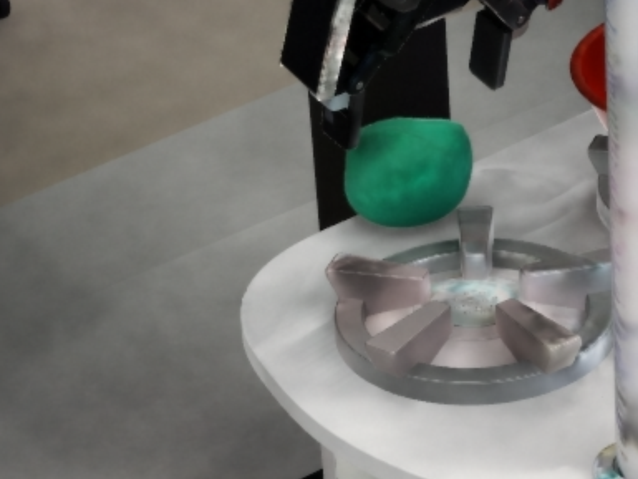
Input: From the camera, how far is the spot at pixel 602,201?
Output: 1.236 m
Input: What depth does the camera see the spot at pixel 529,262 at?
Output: 1.194 m
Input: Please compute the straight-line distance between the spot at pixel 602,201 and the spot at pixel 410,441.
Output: 0.213 m
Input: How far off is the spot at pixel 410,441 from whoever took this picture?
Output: 1.082 m
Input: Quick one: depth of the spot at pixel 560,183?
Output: 1.278 m
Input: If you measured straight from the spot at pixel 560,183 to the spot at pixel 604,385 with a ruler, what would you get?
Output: 0.192 m
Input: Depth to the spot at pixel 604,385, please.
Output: 1.111 m
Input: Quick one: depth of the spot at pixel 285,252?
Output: 1.235 m
